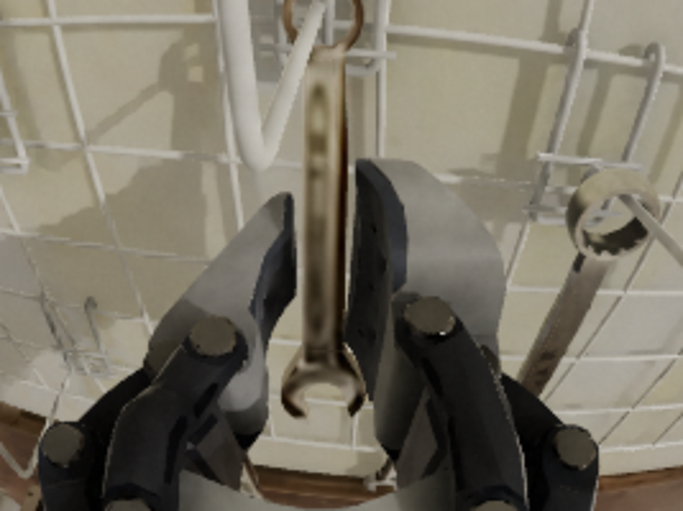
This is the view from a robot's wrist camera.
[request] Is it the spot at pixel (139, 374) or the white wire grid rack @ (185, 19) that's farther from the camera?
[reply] Between the spot at pixel (139, 374) and the white wire grid rack @ (185, 19), the more distant from the lens is the white wire grid rack @ (185, 19).
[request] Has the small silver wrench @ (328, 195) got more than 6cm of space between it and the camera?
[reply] Yes.
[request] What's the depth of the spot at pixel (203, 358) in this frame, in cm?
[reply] Seen from the camera, the spot at pixel (203, 358) lies at a depth of 7.8cm.
